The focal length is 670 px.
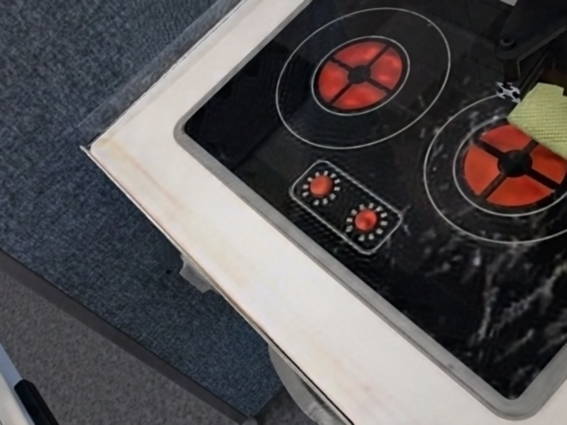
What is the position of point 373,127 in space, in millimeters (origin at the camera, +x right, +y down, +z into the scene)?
(51, -49, 383)

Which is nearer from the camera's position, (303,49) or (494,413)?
(494,413)

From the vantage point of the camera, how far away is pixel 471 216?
33.4 cm

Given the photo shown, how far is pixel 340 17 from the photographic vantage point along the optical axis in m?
0.437

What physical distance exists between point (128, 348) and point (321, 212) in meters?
0.510

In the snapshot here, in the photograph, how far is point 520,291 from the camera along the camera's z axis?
0.307 meters

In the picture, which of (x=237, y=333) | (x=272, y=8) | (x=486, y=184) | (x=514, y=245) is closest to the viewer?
(x=514, y=245)

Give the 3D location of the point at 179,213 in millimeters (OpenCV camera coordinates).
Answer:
(-64, 1, 409)

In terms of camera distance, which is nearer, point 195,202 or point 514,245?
point 514,245

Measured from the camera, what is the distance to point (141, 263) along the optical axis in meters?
0.752

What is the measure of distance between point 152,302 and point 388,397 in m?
0.526

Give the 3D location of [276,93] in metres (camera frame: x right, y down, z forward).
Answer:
(-0.004, -0.075, 0.424)

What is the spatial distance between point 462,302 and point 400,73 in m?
0.149

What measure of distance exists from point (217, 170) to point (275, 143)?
0.128 ft

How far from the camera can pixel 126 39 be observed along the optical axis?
60.8cm

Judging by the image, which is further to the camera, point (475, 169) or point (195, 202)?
point (195, 202)

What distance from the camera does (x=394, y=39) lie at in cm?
41.1

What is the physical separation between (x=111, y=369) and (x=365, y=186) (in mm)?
950

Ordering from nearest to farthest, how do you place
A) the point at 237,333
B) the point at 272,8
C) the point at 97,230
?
the point at 272,8, the point at 97,230, the point at 237,333

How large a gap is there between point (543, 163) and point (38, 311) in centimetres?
119.1

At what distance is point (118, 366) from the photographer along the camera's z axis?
1195 millimetres

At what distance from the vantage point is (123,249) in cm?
72.6

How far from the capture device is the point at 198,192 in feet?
1.351
